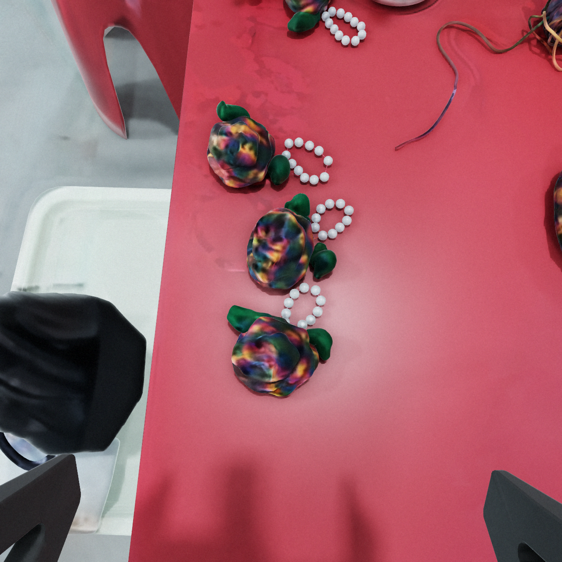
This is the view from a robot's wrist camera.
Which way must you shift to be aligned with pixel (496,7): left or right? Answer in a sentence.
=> For pixel (496,7), it's right.
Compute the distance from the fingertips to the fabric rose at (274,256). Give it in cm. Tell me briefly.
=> roughly 18.4 cm
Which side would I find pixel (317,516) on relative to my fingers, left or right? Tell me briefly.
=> Right, I think.
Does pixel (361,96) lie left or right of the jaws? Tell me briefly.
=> Going by the photo, right.
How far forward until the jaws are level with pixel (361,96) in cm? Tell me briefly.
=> 28.2 cm from the fingertips.
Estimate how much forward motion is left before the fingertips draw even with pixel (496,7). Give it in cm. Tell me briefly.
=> Roughly 33.1 cm ahead of the tips.
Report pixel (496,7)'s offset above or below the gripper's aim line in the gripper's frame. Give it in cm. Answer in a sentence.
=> Offset is 18.4 cm up.
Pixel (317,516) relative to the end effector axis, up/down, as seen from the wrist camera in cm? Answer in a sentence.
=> Moving 14.0 cm down aligns it.
